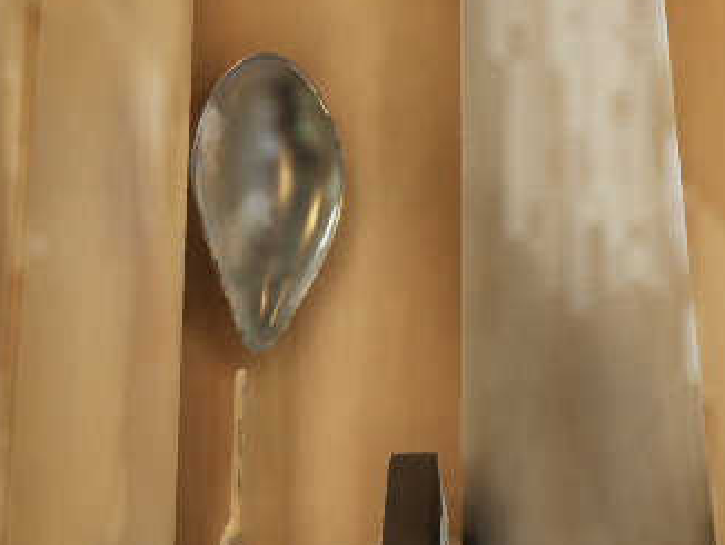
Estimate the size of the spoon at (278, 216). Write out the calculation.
Real span: about 4.3 cm
Edge pixels: (239, 60), (300, 304)
Apparent span = sqrt((300 - 239)^2 + (304 - 60)^2) = 252 px
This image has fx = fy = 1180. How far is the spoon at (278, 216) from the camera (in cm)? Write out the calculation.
Depth = focal length * real span / apparent span = 1180 * 4.3 / 252 = 20.1 cm
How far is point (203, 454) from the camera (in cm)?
20.6
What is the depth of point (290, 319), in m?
0.203
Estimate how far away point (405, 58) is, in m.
0.221
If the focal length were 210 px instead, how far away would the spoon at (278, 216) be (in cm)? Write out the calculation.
Depth = focal length * real span / apparent span = 210 * 4.3 / 252 = 3.6 cm
